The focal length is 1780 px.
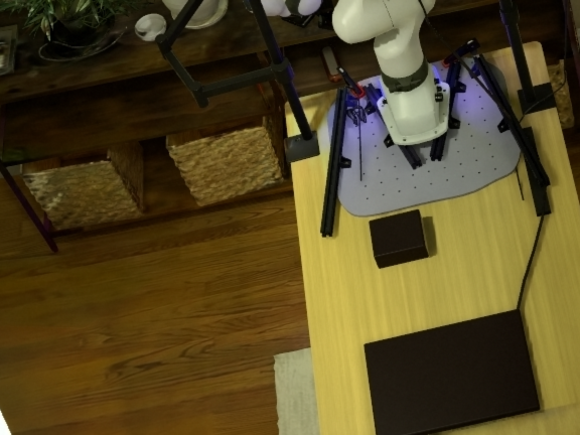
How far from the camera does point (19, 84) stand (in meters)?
5.140

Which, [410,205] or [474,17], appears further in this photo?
[474,17]

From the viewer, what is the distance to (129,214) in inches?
220.89

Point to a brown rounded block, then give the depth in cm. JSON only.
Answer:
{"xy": [331, 62], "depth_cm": 526.0}

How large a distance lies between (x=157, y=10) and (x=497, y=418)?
1841 mm

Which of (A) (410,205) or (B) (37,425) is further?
(B) (37,425)

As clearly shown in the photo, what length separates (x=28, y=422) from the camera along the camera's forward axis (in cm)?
539.6

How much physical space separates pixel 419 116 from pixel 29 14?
4.345ft

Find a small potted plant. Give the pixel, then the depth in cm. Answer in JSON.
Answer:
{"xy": [81, 19], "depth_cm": 510.5}

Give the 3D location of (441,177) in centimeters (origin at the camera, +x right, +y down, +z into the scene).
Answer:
(37.2, -9.8, 435.1)

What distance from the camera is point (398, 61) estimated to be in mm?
4297

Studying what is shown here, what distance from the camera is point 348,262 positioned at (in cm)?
428.5

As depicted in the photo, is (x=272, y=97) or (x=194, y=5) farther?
(x=272, y=97)

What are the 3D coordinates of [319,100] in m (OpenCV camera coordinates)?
(0.077, -0.305, 4.627)

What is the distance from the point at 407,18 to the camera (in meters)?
4.198

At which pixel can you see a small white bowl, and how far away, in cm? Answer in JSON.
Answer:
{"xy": [158, 22], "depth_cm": 512.8}

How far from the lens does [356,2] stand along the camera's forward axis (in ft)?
13.667

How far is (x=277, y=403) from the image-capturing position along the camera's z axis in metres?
5.189

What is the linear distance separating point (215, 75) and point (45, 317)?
95.4 centimetres

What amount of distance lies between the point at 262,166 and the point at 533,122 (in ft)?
4.167
